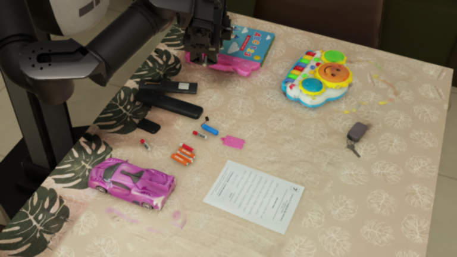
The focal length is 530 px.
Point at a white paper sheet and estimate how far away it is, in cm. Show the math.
Position in the image: (260, 188)
Edge pixels: (216, 179), (294, 211)
Apparent size = sqrt((294 - 216)^2 + (211 - 179)^2) = 84 px
Actual size: about 21.3 cm
Distance = focal length * actual size / apparent size = 530 * 21.3 / 84 = 134.4 cm
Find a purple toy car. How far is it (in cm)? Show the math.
Position in the image: (132, 179)
Edge pixels: (125, 200), (137, 165)
Apparent size = sqrt((137 - 125)^2 + (200 - 165)^2) = 37 px
Actual size: about 8.9 cm
Distance = focal length * actual size / apparent size = 530 * 8.9 / 37 = 127.5 cm
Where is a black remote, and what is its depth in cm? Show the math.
Position in the image: (145, 82)
Edge pixels: (138, 83), (196, 89)
Apparent size = sqrt((196 - 138)^2 + (89 - 83)^2) = 58 px
Actual size: about 17.4 cm
Distance = focal length * actual size / apparent size = 530 * 17.4 / 58 = 159.0 cm
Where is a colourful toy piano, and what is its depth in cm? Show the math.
Position in the image: (327, 80)
Edge pixels: (296, 62), (343, 94)
Apparent size = sqrt((343 - 296)^2 + (94 - 62)^2) = 57 px
Actual size: about 18.1 cm
Distance = focal length * actual size / apparent size = 530 * 18.1 / 57 = 168.3 cm
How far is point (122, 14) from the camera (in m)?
1.006
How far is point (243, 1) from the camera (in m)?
2.948
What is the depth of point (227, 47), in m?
1.724
